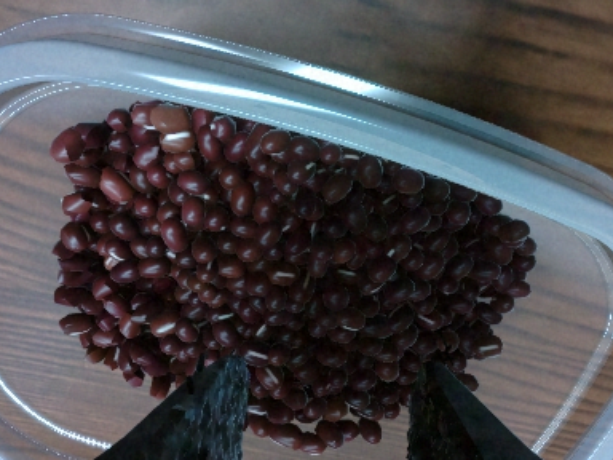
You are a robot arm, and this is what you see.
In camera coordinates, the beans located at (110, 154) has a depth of 12.3 cm.
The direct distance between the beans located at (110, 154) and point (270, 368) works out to 7.2 cm.
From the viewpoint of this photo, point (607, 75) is 13.7 cm away.
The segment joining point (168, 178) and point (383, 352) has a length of 7.8 cm.
